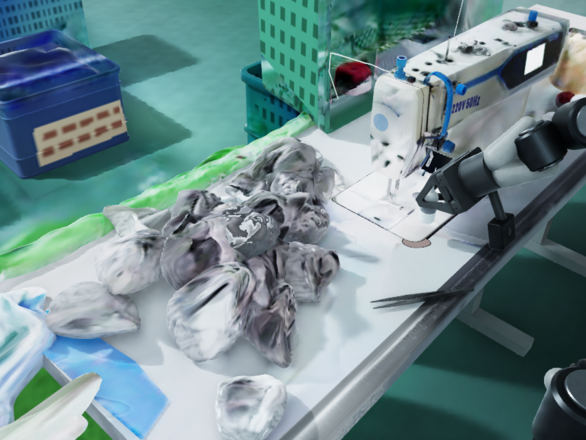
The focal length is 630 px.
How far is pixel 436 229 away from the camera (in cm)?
102.8

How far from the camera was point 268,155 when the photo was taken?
3.429 ft

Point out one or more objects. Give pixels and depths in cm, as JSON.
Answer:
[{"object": "light blue cloth", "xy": [10, 360], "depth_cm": 78.9}, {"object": "grey cloth", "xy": [198, 251], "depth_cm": 81.7}]

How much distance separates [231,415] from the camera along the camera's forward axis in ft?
2.288

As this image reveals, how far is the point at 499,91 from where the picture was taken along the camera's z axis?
1086 millimetres

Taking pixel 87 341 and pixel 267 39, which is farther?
pixel 267 39

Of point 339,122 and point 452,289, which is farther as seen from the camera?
point 339,122

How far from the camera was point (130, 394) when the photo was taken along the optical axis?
759 mm

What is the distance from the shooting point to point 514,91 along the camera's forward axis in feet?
3.697

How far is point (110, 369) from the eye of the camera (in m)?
0.789

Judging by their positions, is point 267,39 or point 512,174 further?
point 267,39

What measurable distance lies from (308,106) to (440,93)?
0.372 metres

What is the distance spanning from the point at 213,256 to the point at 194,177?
319 mm

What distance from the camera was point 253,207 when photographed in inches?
38.23

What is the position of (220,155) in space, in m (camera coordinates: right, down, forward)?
(-0.137, -0.122, 1.191)

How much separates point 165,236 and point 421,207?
1.277 feet

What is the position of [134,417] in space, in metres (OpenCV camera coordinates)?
(-0.182, 0.228, 0.734)

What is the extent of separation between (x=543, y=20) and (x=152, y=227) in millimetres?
795
